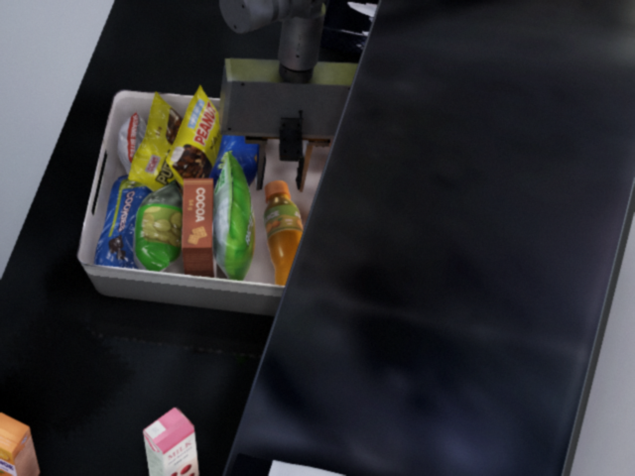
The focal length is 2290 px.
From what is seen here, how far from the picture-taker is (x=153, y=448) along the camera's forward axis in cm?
255.8

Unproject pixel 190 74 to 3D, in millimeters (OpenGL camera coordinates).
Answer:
(-164, 210, -2954)

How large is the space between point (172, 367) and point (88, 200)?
0.260 metres

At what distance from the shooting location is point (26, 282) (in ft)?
9.162

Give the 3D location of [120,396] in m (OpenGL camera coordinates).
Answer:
(-0.233, -0.187, -2.711)

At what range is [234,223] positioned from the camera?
104.45 inches

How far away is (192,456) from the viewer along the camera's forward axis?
260.4 centimetres

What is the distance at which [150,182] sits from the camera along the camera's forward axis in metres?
2.769

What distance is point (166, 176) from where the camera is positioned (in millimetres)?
2779

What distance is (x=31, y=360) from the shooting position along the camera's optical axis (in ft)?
8.976

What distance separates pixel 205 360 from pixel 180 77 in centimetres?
41.5

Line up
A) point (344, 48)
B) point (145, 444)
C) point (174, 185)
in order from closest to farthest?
point (145, 444) < point (174, 185) < point (344, 48)

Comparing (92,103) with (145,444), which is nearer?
(145,444)

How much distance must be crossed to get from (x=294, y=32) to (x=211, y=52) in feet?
1.196

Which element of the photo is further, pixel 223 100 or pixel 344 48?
pixel 344 48

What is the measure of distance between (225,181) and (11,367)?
1.113 feet

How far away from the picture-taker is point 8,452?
100.13 inches

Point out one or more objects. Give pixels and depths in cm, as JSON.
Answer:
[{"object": "brown biscuit box", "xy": [193, 208], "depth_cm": 269.5}, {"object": "green snack bag", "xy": [229, 222], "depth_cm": 265.3}, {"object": "milk carton", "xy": [168, 433], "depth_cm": 254.9}]
